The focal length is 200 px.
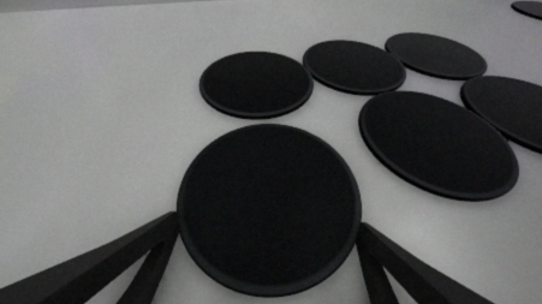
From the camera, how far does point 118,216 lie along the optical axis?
11.5 centimetres

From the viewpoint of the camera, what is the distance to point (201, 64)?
0.219 metres

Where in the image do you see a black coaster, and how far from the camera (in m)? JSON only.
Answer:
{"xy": [524, 112], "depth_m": 0.173}

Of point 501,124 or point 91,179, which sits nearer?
point 91,179

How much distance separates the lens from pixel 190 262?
10.1 cm

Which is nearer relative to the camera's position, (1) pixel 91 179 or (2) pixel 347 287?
(2) pixel 347 287

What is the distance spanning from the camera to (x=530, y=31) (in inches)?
11.71

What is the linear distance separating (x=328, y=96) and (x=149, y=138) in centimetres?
15.8

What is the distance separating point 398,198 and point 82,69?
0.313 m

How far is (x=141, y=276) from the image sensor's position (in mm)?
87

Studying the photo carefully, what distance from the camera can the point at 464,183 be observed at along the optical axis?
0.128 metres

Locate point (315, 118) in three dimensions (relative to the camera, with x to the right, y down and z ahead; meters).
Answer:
(0.038, -0.029, 0.169)

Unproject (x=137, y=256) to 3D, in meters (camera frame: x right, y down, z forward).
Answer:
(-0.052, 0.041, 0.078)

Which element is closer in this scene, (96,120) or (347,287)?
(347,287)

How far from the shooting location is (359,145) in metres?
0.151

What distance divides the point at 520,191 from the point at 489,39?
0.916 ft

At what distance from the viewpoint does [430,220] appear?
0.117 metres

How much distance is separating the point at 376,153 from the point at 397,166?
0.051 feet
